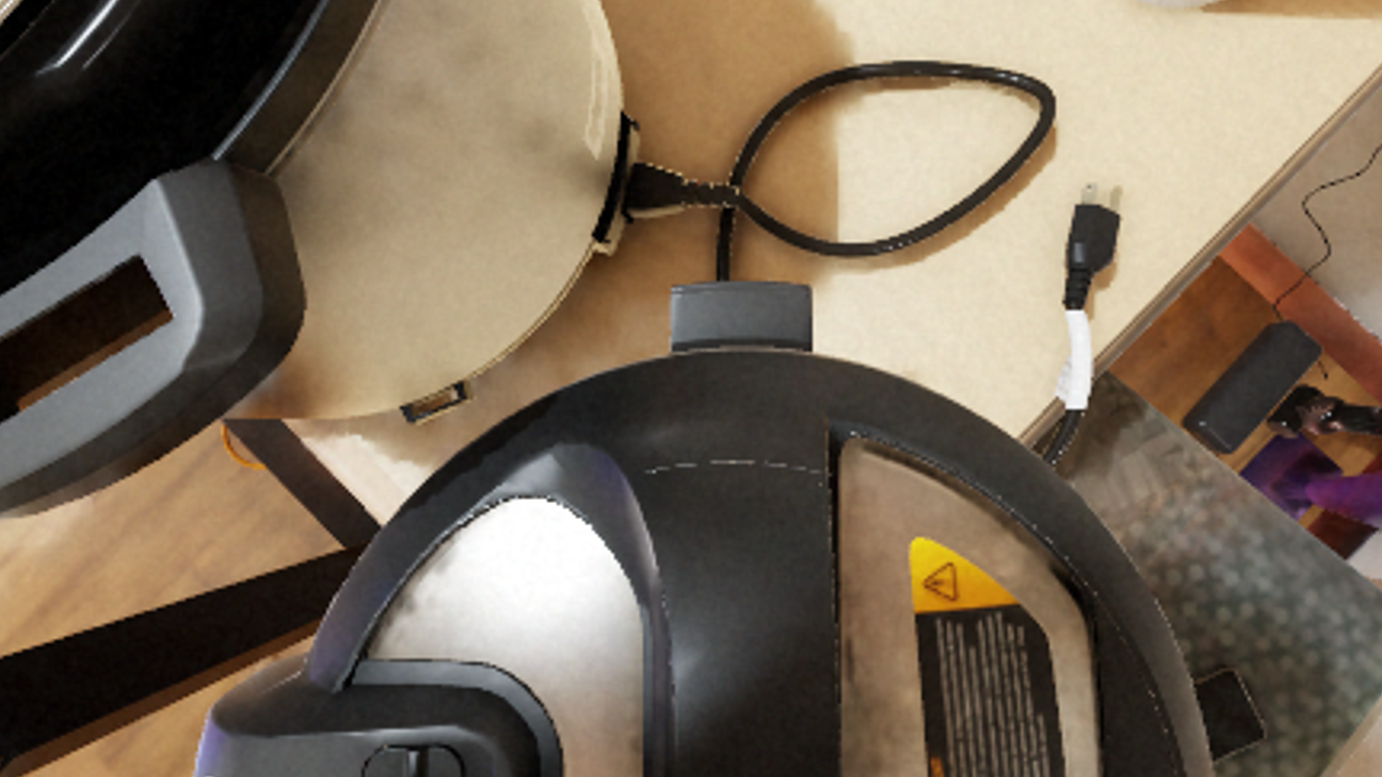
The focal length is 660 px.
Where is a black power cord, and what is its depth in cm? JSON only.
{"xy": [1028, 87], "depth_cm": 32.3}
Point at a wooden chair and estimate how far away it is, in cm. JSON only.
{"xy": [1207, 535], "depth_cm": 59.9}
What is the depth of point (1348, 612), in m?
0.597
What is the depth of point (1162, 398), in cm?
108.3
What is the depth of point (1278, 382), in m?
1.024
